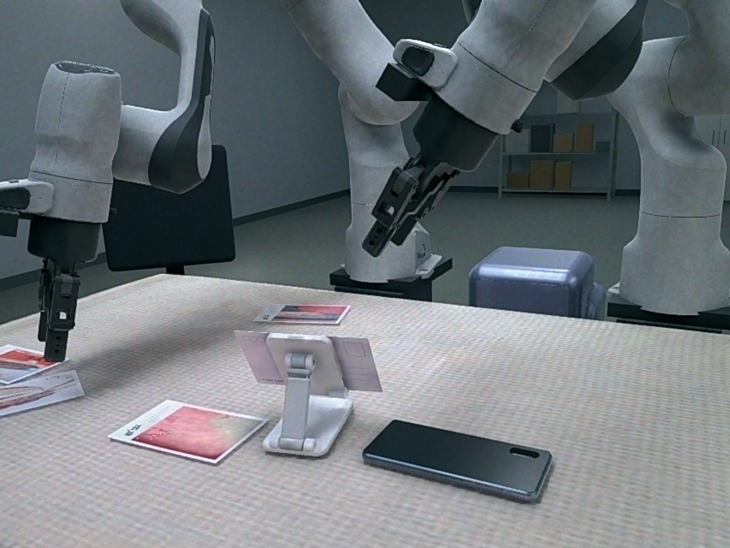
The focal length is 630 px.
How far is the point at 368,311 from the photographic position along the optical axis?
1023 mm

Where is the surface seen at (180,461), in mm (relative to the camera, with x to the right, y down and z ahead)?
(-176, 178, 598)

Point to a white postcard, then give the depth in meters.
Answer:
(44,391), 0.758 meters

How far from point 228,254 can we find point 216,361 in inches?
53.12

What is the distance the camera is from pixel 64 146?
692mm

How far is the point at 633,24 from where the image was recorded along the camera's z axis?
596mm

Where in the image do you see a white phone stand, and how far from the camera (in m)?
[312, 358], 0.605 m

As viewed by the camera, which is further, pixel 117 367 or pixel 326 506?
pixel 117 367

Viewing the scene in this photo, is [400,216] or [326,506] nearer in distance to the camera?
[326,506]

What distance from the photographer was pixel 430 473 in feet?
1.795

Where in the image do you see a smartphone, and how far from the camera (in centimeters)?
(392, 446), 58.7 centimeters

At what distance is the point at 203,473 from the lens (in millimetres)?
575

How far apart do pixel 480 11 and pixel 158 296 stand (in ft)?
2.695

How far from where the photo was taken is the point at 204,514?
51.6cm

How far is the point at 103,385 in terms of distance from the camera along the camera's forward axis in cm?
77.6

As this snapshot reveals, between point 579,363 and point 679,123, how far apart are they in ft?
1.300

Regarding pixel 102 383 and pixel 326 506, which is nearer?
pixel 326 506

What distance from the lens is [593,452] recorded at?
583 mm

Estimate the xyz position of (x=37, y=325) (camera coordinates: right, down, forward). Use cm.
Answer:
(-53.1, 8.4, 101.7)

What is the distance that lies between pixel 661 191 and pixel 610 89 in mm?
324
